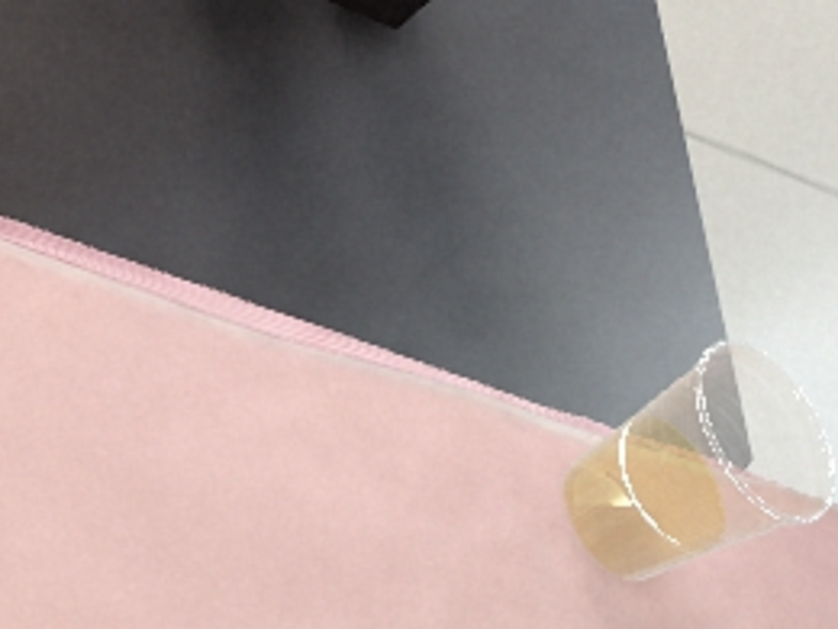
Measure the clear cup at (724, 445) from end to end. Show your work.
Real size: about 9.0 cm
Edge pixels: (561, 501), (815, 415)
Size in the image = sqrt((815 - 561)^2 + (501 - 415)^2) = 268 px
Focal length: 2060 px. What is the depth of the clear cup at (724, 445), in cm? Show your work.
Depth = focal length * real size / size in the image = 2060 * 9.0 / 268 = 69.2 cm
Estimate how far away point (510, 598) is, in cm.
67.1
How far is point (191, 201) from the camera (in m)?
0.943
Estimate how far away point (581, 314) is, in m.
1.094
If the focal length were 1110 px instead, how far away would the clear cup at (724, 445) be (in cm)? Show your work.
Depth = focal length * real size / size in the image = 1110 * 9.0 / 268 = 37.3 cm
